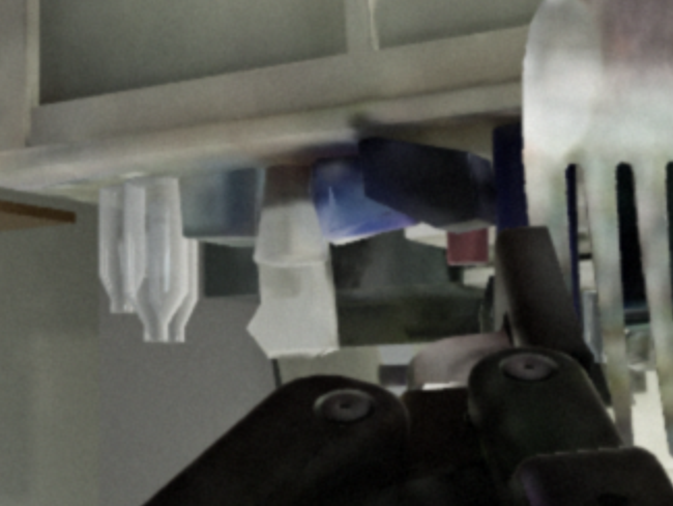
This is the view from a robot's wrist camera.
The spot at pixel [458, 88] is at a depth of 1.21 m.
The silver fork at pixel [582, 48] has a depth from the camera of 0.17 m.
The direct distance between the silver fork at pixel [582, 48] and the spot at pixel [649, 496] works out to 0.09 m.
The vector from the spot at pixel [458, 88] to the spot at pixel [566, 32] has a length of 1.05 m.
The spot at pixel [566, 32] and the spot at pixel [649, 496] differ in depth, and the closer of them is the spot at pixel [649, 496].
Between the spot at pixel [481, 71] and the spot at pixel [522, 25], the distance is 0.06 m.
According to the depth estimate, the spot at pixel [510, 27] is 1.25 m from the camera.
